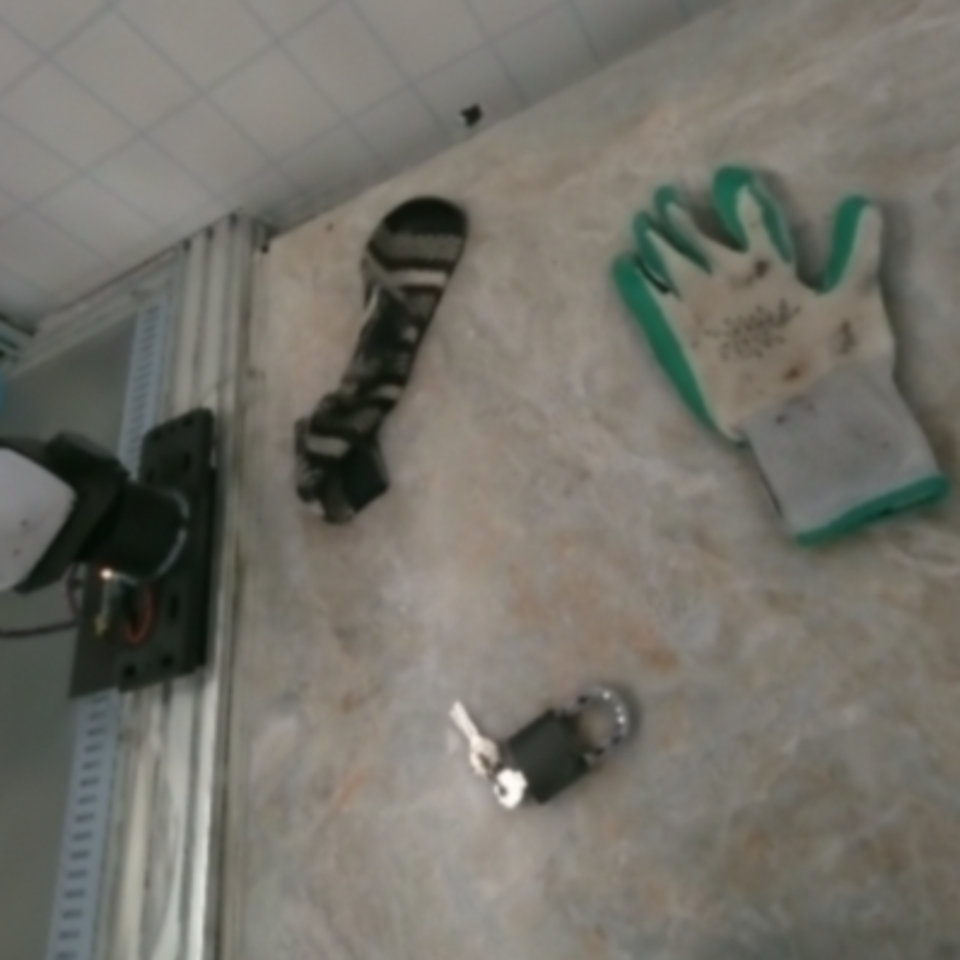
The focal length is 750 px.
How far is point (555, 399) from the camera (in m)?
0.446
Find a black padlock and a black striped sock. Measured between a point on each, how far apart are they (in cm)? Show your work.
Black padlock: pixel (543, 761), depth ≈ 35.1 cm
Black striped sock: pixel (394, 312), depth ≈ 51.5 cm
Difference across the image ≈ 24.0 cm
Depth difference = 51.5 - 35.1 = 16.4 cm
Total distance = sqrt(difference across the image^2 + depth difference^2) = sqrt(24.0^2 + 16.4^2) = 29.1 cm
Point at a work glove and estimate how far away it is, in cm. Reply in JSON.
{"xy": [748, 307], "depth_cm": 39.5}
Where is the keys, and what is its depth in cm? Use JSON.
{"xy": [486, 751], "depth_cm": 37.6}
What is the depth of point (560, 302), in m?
0.474
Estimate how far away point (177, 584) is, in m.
0.518
